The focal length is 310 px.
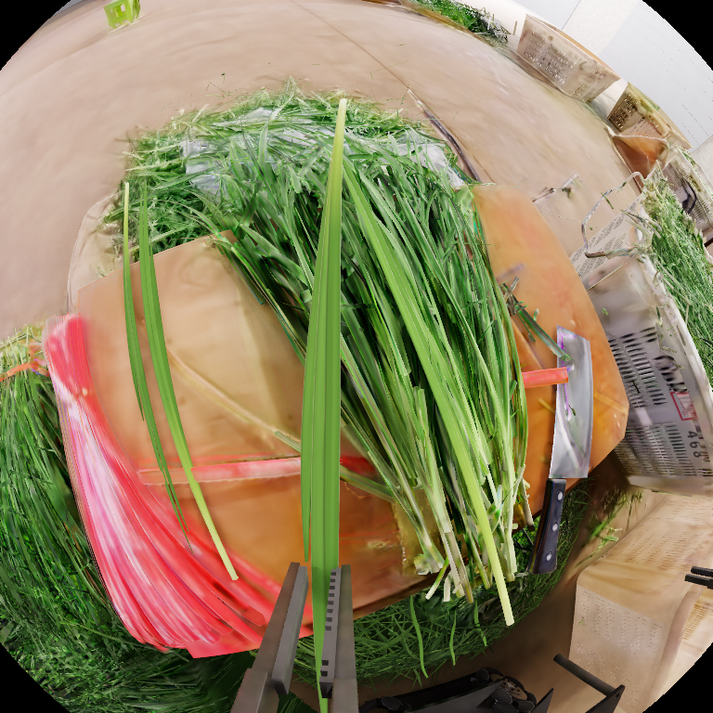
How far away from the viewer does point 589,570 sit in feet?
1.652

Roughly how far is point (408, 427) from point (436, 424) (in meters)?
0.020

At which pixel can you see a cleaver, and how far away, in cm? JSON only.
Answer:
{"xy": [543, 554], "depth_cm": 22.4}

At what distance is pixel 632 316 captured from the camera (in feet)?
1.206

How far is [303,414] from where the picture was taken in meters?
0.123

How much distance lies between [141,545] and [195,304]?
0.213 metres

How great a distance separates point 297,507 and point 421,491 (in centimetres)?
10.2

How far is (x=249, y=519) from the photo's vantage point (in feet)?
0.705

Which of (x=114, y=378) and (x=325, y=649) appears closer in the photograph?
(x=325, y=649)

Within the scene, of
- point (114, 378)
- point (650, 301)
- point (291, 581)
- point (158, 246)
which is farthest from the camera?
point (158, 246)

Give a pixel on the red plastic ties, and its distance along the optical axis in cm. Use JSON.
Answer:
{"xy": [134, 542], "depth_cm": 17.9}

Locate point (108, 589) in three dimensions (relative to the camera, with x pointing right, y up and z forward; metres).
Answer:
(-0.225, -0.210, 0.164)

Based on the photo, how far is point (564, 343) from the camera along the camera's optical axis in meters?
0.294

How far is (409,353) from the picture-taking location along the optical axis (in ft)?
0.716

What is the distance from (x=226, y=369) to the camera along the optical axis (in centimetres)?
24.1

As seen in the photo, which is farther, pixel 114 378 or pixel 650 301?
pixel 650 301

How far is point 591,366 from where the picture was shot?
11.75 inches

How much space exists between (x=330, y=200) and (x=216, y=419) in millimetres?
182

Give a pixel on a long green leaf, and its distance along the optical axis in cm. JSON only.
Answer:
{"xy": [326, 484], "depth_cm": 11.3}

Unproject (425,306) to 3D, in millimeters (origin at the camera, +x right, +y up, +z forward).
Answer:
(49, 35, 216)

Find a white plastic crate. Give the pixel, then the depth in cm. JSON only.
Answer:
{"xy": [664, 410], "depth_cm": 38.7}
